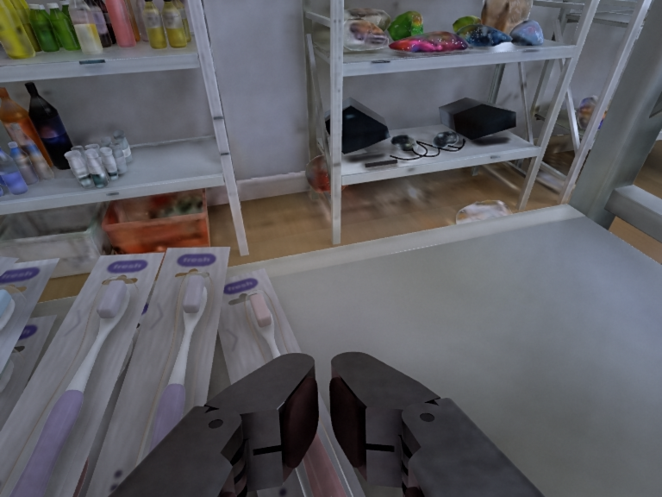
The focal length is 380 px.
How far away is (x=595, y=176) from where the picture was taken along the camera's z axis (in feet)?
1.140

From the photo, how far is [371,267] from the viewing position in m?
0.304

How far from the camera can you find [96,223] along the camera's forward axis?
1757mm

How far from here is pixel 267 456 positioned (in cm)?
14.3

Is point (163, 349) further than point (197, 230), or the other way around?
point (197, 230)

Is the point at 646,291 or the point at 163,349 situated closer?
the point at 163,349

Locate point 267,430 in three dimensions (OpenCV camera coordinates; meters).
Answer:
(-0.024, 0.068, 0.141)

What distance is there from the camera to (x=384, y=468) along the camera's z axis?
14.3 centimetres

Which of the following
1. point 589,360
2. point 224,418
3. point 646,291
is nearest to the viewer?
point 224,418

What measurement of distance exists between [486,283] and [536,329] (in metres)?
0.049

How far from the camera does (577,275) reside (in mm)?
294

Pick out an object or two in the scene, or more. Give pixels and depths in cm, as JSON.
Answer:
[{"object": "pink bottle", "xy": [121, 32], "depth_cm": 142.0}, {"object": "green drink", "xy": [48, 41], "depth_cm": 137.3}, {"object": "large dark bottle", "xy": [46, 120], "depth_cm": 159.4}]

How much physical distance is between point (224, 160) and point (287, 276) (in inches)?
55.62

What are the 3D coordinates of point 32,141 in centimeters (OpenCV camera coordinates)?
(-124.6, -44.4, 156.9)

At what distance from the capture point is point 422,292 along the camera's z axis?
281 mm

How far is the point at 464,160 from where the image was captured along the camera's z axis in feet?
6.178

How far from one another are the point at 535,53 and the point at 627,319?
1792 millimetres

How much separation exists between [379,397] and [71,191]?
71.32 inches
